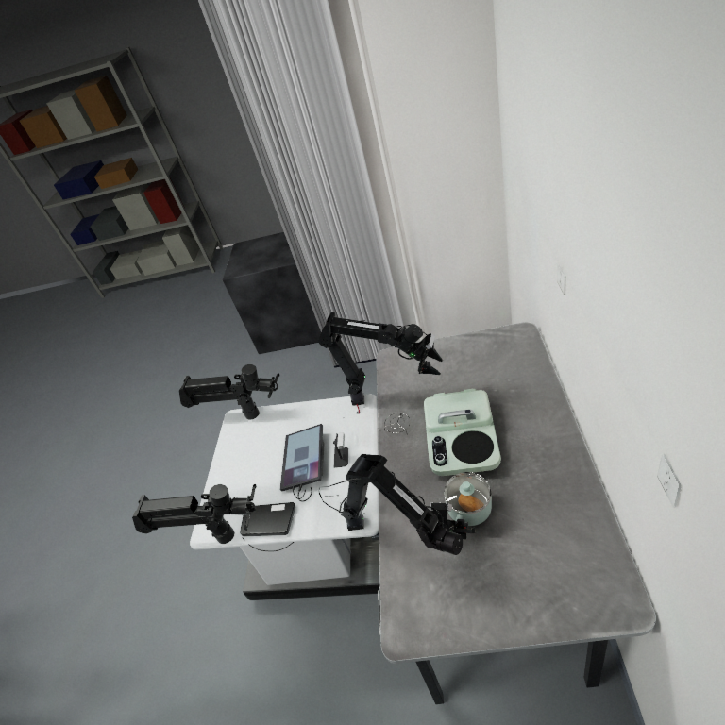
1. Estimate the camera's range to the lid at (464, 493).
176 centimetres.
2. Is point (510, 226) nearer the camera than the green breakfast machine at (450, 419) is?
No.
3. Estimate the distance from the camera to the display at (303, 446).
217 centimetres.
4. What distance is point (668, 588) from the camera at?
136 centimetres.
